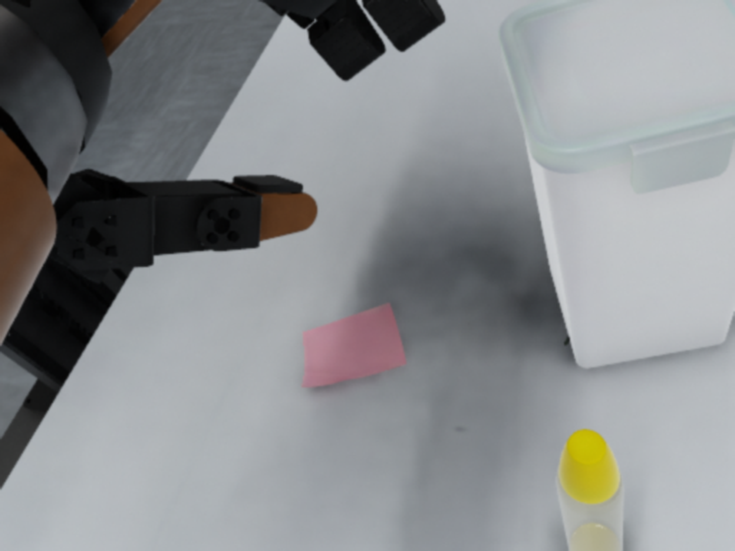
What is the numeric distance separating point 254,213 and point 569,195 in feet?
0.401

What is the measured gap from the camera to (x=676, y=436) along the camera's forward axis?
350mm

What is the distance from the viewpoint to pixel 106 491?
0.429 m

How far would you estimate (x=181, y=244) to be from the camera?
0.238m

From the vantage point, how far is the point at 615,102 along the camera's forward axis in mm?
256

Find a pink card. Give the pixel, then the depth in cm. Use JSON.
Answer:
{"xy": [340, 346], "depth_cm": 44.2}

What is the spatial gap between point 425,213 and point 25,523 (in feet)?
1.104

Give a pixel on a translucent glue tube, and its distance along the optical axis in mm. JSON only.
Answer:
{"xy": [607, 515], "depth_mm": 246}

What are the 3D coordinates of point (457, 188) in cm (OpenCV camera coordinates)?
(6.6, -6.4, 49.8)

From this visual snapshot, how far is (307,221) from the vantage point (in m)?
0.272

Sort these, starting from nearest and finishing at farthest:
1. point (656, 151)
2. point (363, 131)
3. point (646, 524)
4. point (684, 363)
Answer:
point (656, 151) → point (646, 524) → point (684, 363) → point (363, 131)

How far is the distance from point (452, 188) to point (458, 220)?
0.104ft

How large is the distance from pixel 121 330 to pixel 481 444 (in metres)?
0.287

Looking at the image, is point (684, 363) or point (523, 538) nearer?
point (523, 538)

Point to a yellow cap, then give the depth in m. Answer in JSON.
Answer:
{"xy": [577, 478], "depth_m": 0.228}

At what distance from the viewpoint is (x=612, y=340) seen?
1.180 ft

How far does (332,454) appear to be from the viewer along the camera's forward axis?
0.400 metres

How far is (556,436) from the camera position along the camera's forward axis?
14.49 inches

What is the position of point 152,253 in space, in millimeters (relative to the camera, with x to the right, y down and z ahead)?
(-72, -7, 226)

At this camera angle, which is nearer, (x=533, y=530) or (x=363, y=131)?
(x=533, y=530)
